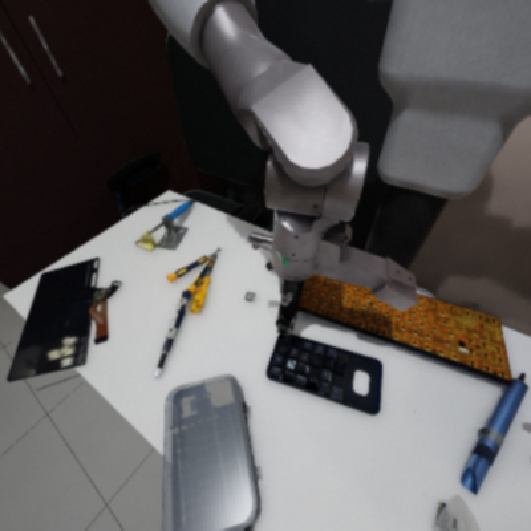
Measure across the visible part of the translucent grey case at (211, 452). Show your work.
Actual size ≈ 10.6 cm
Opposite edges: (163, 452), (251, 452)
Size in the image = 251 - 163 = 88 px
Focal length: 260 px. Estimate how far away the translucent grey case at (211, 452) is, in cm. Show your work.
Depth = focal length * actual size / size in the image = 260 * 10.6 / 88 = 31.3 cm
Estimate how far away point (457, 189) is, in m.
0.458
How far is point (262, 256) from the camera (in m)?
0.580
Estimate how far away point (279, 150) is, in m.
0.184
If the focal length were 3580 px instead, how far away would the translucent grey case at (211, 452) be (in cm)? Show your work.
Depth = focal length * actual size / size in the image = 3580 * 10.6 / 88 = 431.2 cm
